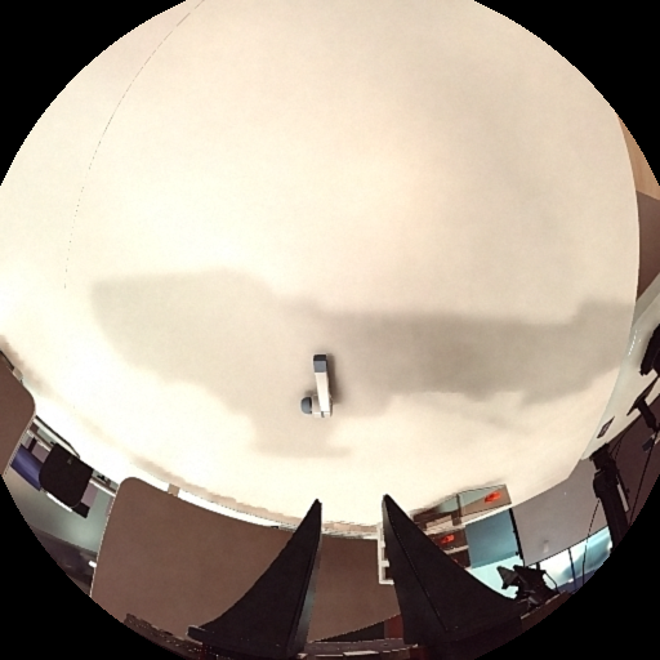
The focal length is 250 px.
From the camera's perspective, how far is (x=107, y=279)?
9.3 centimetres

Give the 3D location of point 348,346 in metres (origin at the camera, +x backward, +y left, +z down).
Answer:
(-0.117, -0.009, 0.008)

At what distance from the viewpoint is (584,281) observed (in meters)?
0.087

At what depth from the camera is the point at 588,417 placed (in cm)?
19.5

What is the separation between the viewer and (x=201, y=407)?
15.6 centimetres

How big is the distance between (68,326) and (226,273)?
160mm

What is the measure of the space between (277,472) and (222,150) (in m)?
0.265

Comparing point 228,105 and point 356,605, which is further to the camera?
point 356,605

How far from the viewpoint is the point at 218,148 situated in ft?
0.211

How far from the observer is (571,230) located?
72mm

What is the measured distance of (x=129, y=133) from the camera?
5.3 centimetres

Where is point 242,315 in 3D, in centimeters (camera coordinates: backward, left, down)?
(-10.7, 3.9, -0.7)

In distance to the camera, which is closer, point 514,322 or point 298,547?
point 298,547

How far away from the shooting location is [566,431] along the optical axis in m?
0.208

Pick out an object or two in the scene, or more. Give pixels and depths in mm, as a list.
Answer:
- white wireless earphone [321, 407]: 128 mm

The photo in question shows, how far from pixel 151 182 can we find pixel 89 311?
4.06 inches

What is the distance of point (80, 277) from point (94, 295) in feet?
0.051

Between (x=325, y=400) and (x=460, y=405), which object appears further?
(x=460, y=405)
